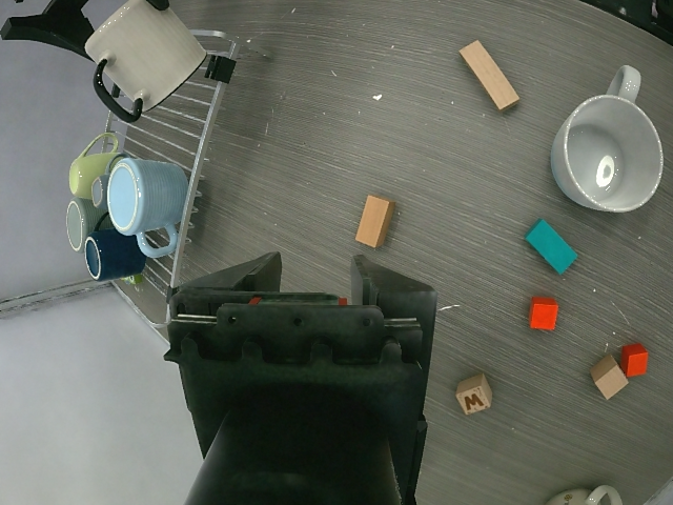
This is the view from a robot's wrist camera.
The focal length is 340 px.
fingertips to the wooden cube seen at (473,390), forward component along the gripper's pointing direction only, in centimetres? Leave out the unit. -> 10.0
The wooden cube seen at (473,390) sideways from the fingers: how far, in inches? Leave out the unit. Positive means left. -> -6.1
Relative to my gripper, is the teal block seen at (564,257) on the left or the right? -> right
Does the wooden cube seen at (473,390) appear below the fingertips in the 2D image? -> Yes.
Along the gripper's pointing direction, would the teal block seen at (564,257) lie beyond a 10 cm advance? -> No.
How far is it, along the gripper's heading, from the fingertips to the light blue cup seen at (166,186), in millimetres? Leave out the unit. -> 216
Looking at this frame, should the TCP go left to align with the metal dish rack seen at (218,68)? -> Yes.
